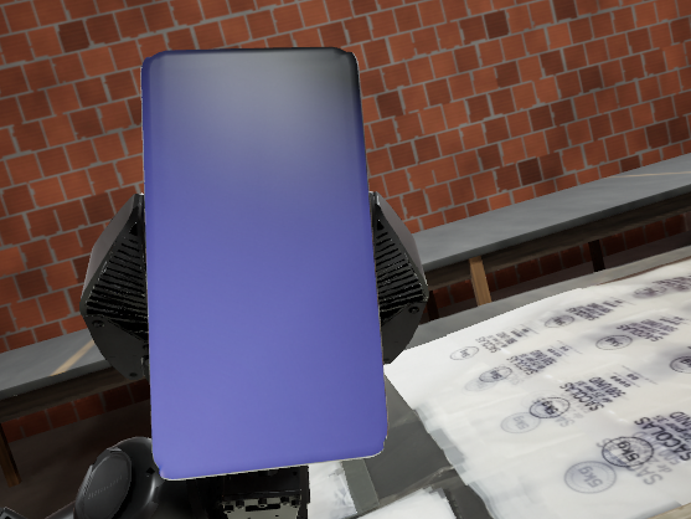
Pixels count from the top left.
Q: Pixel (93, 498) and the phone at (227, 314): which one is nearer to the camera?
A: The phone at (227, 314).
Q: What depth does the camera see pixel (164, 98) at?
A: 20.7 cm.
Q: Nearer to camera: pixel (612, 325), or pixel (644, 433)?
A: Pixel (644, 433).
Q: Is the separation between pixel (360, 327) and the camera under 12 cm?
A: Nope.
